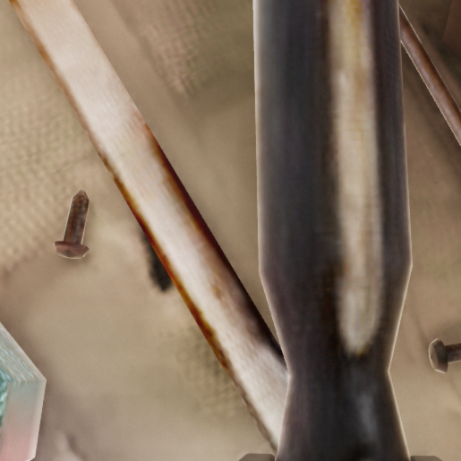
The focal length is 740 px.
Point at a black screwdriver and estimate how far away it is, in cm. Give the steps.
Pixel: (330, 432)
Edge pixels: (258, 245), (411, 242)
Size in the image = √((411 − 258)² + (245 − 242)²) = 153 px
True size ≈ 2.1 cm
Distance from the camera = focal length × true size ÷ size in the image = 740 × 2.1 ÷ 153 = 10.2 cm
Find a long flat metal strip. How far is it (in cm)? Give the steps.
Pixel: (192, 237)
Edge pixels: (139, 224), (189, 195)
Size in the image = √((189 − 139)² + (224 − 195)²) = 58 px
True size ≈ 1.2 cm
Distance from the camera = focal length × true size ÷ size in the image = 740 × 1.2 ÷ 58 = 15.3 cm
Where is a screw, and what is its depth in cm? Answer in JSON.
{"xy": [444, 354], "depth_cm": 15.1}
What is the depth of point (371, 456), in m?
0.093
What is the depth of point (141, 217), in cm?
15.9
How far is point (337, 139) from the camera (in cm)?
9.7
